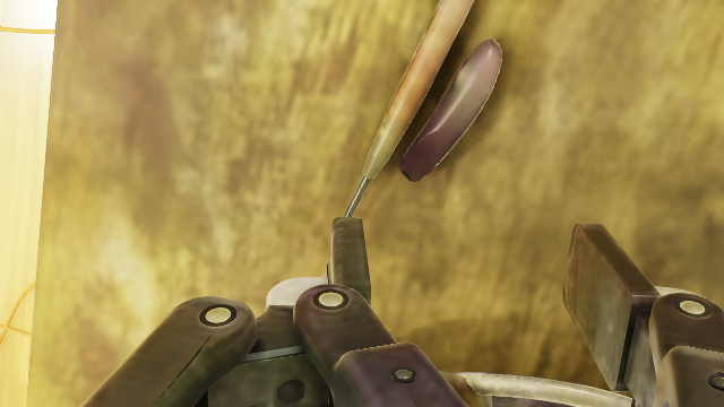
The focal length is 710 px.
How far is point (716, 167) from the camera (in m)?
0.233
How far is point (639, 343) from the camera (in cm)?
13.0
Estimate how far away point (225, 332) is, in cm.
11.0
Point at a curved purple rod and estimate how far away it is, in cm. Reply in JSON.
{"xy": [445, 136], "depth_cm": 21.7}
